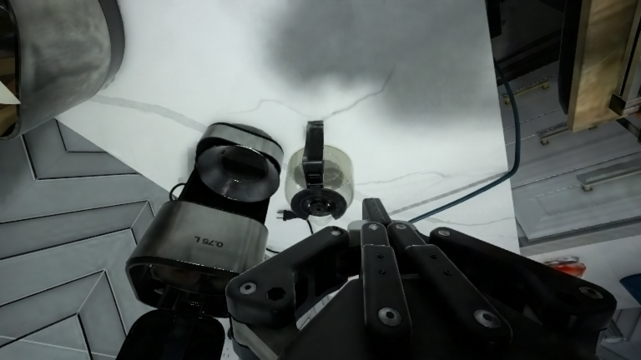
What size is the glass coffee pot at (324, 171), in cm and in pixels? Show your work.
Real size ≈ 14.1 cm
Opposite edges: (301, 218), (338, 146)
Apparent size = √((338 − 301)² + (218 − 146)²) = 81 px
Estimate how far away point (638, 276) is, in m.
0.772
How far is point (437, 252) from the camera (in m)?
0.096
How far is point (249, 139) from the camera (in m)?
0.422
